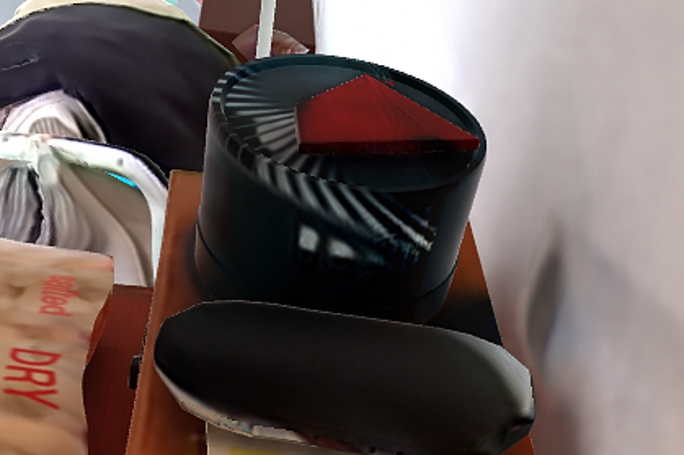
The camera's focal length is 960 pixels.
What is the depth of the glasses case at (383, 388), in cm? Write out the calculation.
Real span ≈ 14.5 cm
Edges: (153, 350), (535, 414)
Span in the image = √((535 − 153)² + (414 − 350)²) = 387 px
Distance = focal length × real span ÷ span in the image = 960 × 14.5 ÷ 387 = 36.0 cm
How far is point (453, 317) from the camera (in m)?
0.475
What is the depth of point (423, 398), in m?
0.356
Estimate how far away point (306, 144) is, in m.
0.396
